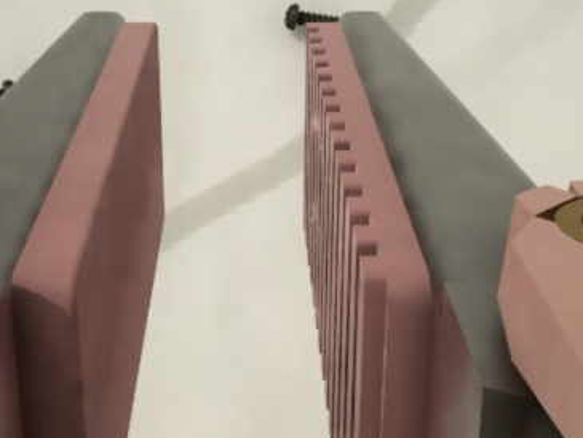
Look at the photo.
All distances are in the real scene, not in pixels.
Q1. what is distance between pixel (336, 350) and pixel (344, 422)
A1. 6 mm

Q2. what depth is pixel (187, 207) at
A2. 175 mm

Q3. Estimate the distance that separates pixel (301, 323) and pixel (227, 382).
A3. 14 mm

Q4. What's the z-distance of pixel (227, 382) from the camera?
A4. 172 mm

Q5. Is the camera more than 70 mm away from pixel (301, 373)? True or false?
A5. true

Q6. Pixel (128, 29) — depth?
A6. 102 mm

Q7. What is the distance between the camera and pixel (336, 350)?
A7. 72 mm

